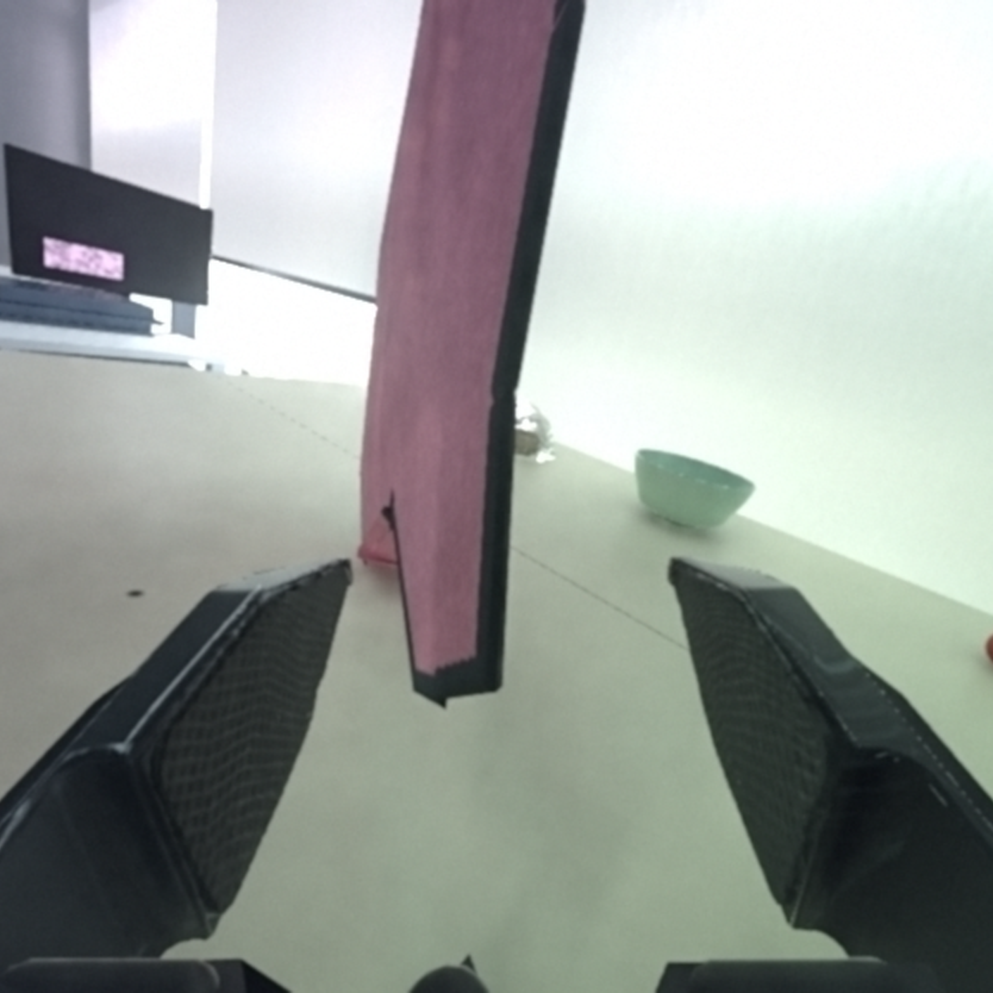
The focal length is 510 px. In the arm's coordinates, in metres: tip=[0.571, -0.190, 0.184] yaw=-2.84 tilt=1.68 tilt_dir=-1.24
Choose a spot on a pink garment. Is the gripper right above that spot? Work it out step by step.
Pink garment: pixel (430, 274)
Where the gripper would land: (414, 958)
Offset right in the picture ≈ -0.047 m (measured parallel to the ground, though from here the point appears right of the landing spot)
Offset up in the picture ≈ 0.110 m
Picture right, in the arm's axes = (cos(yaw), sin(yaw)) = (cos(-2.84), sin(-2.84)) = (-0.955, -0.297)
Picture up, in the arm's axes = (-sin(yaw), cos(yaw)) = (0.297, -0.955)
Move = offset right × picture right + offset up × picture up = -0.047 × (-0.955, -0.297) + 0.110 × (0.297, -0.955) = (0.078, -0.091) m
Goal = tip + move = (0.571, -0.190) + (0.078, -0.091) = (0.649, -0.281) m
Length of the move = √(0.078² + (-0.091)²) = 0.120 m
Lined up (within 0.02 m)? 0.120 ≥ 0.02, so no
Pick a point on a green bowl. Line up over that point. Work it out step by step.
Green bowl: pixel (695, 495)
Where the gripper would land: (414, 958)
Offset right in the picture ≈ 0.190 m
Offset up in the picture ≈ 0.399 m
Picture right, in the arm's axes = (cos(yaw), sin(yaw)) = (cos(-2.84), sin(-2.84)) = (-0.955, -0.297)
Picture up, in the arm's axes = (-sin(yaw), cos(yaw)) = (0.297, -0.955)
Move = offset right × picture right + offset up × picture up = 0.190 × (-0.955, -0.297) + 0.399 × (0.297, -0.955) = (-0.063, -0.437) m
Goal = tip + move = (0.571, -0.190) + (-0.063, -0.437) = (0.508, -0.627) m
Length of the move = √((-0.063)² + (-0.437)²) = 0.442 m
Lined up before moving (within 0.02 m)? 0.442 ≥ 0.02, so no
